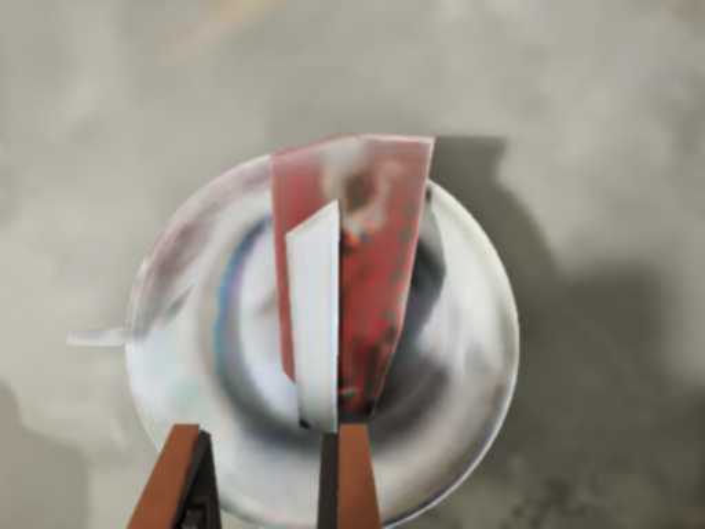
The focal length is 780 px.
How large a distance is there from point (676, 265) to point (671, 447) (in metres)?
0.050

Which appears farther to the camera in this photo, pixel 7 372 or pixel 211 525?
pixel 7 372

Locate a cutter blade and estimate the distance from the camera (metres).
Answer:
[306, 307], 0.184 metres

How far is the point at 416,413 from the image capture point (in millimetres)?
208

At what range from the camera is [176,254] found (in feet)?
0.577

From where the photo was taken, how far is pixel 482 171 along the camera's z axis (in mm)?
212

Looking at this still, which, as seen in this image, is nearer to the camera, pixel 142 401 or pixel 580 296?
pixel 142 401

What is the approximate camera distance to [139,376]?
0.171 m

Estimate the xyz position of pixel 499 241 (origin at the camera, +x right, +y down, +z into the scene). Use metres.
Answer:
(0.040, -0.006, 0.213)

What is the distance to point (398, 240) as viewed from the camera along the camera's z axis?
0.566 feet

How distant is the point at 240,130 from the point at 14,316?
8.0cm

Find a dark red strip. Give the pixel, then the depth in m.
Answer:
(362, 166), 0.162 m

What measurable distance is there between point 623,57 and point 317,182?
10.0 cm

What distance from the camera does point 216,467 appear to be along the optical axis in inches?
7.07

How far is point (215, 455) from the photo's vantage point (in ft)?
0.602

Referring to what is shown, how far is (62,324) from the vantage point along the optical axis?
0.214 metres

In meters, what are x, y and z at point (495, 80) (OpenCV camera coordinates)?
(0.038, -0.050, 0.211)

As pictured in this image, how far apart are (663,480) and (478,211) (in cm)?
9.0

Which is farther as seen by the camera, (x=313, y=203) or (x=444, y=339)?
(x=444, y=339)
